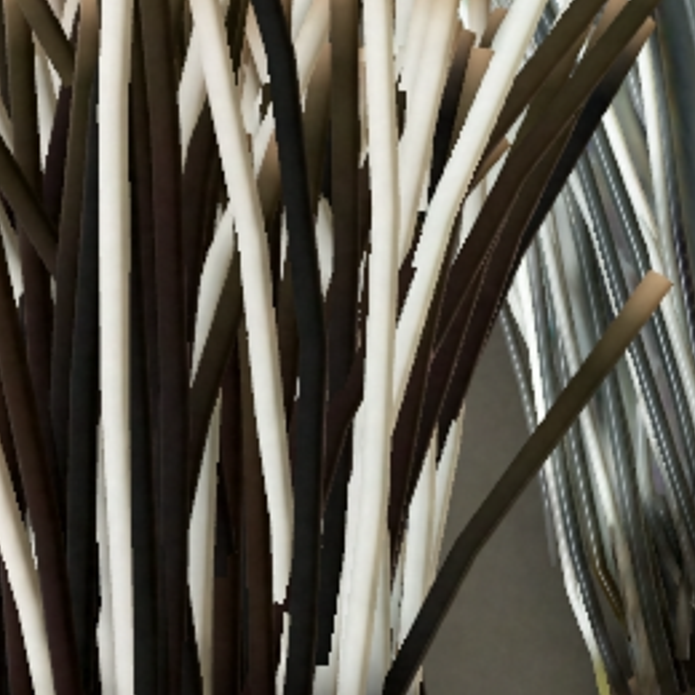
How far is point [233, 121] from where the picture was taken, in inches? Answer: Estimated at 4 in.
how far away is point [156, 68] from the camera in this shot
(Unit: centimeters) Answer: I'd say 9 cm.
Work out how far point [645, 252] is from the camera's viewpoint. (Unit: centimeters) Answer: Roughly 16 cm.
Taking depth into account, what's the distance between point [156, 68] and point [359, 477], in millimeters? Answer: approx 29 mm
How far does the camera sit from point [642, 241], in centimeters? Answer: Point [642, 241] sits about 16 cm away.
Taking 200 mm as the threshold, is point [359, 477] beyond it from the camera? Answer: no
